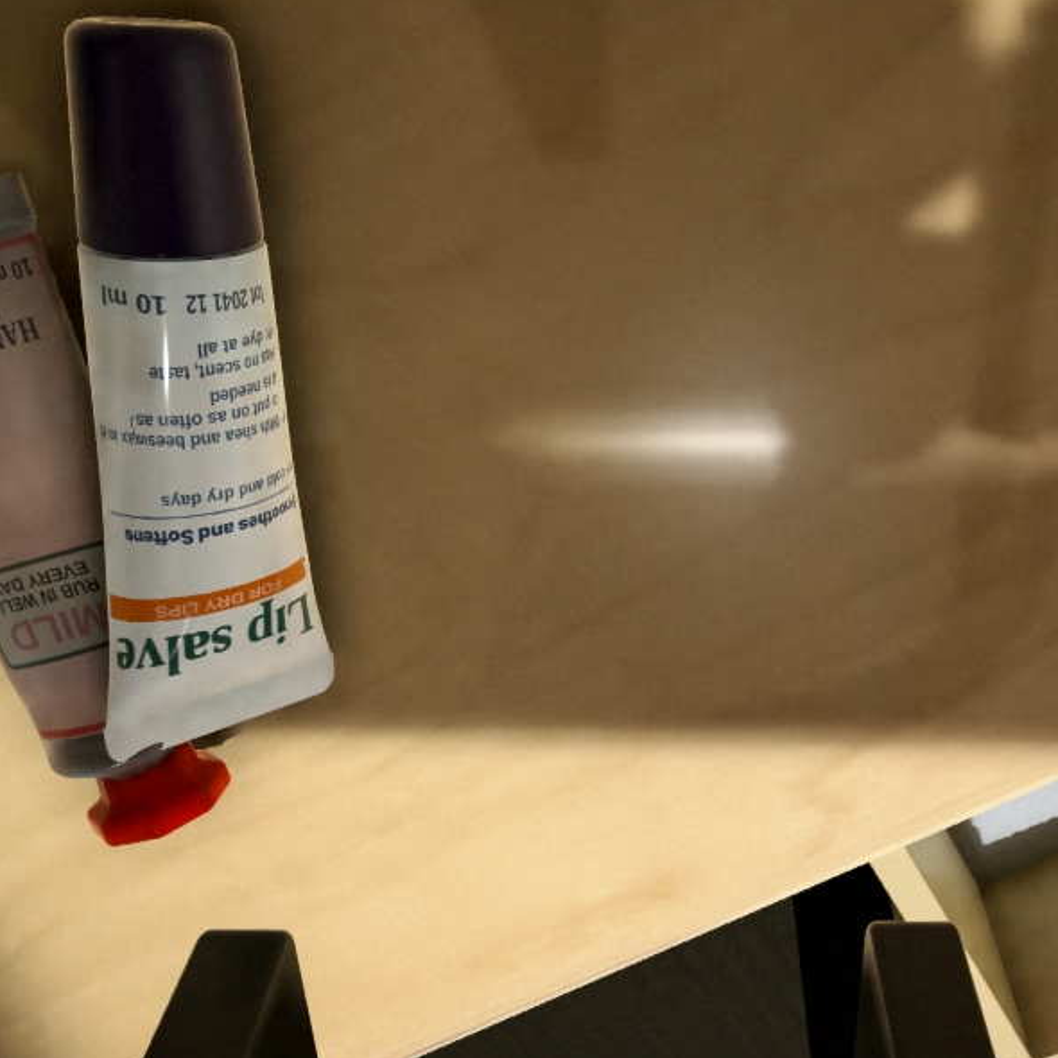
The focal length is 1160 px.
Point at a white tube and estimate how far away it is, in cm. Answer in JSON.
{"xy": [185, 546], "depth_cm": 13.0}
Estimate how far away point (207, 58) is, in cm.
11.2
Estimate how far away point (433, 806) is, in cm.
16.8
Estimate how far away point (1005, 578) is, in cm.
14.9
